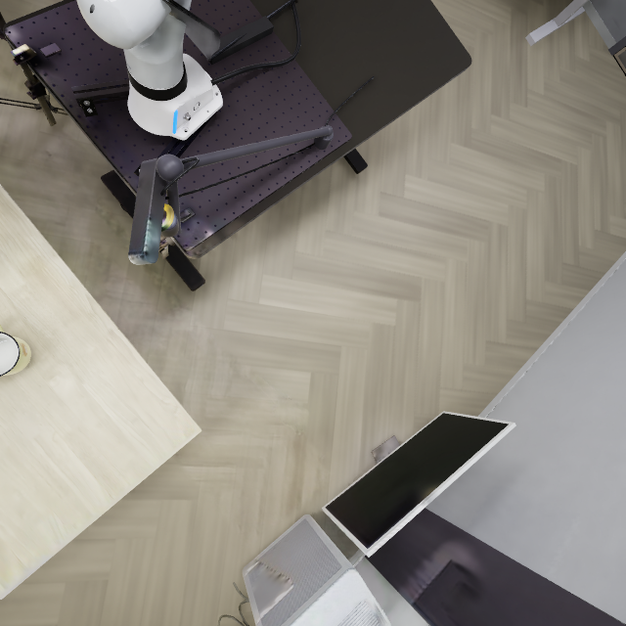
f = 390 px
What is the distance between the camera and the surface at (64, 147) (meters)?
About 1.62 metres

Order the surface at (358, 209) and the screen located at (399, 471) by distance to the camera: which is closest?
The screen located at (399, 471)

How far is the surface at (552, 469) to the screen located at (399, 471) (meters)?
About 0.56 metres

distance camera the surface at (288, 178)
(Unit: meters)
About 1.07 metres

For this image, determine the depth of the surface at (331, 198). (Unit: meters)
About 1.97 metres

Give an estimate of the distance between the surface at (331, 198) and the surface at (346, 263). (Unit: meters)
About 0.35 metres

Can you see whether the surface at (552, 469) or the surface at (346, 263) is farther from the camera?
The surface at (346, 263)

